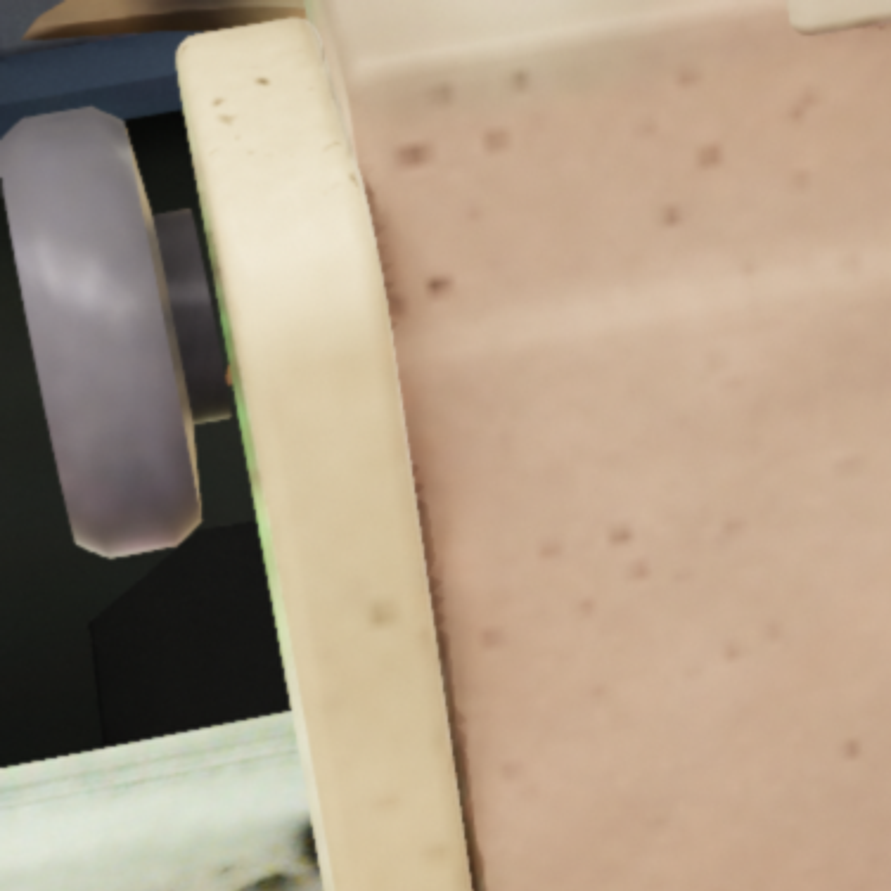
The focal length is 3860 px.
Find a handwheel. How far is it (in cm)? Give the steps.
Position in the image: (65, 171)
Endpoints: (78, 109), (166, 547)
Apparent size = sqrt((166 - 78)**2 + (547 - 109)**2) = 447 px
Actual size ~ 9.0 cm
Depth = focal length * actual size / apparent size = 3860 * 9.0 / 447 = 77.7 cm
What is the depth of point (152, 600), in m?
1.99
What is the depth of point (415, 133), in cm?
75.1
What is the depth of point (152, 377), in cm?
75.6
